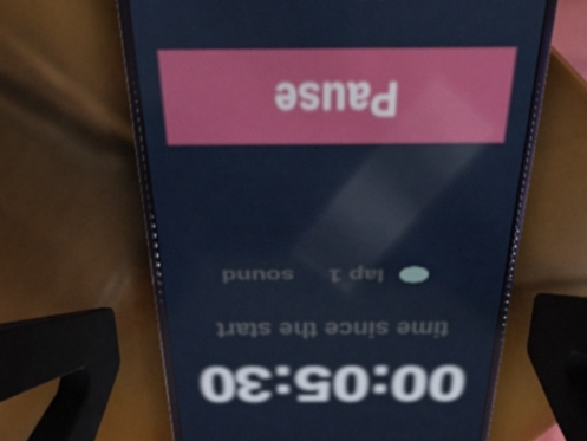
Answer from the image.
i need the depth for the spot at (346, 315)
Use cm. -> 10.8 cm
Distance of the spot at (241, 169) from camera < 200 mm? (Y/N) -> Y
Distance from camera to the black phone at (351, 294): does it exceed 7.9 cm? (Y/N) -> Y
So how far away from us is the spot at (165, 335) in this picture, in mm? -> 111 mm
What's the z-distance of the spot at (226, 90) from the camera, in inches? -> 3.6 in
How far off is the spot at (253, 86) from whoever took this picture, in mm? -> 92 mm
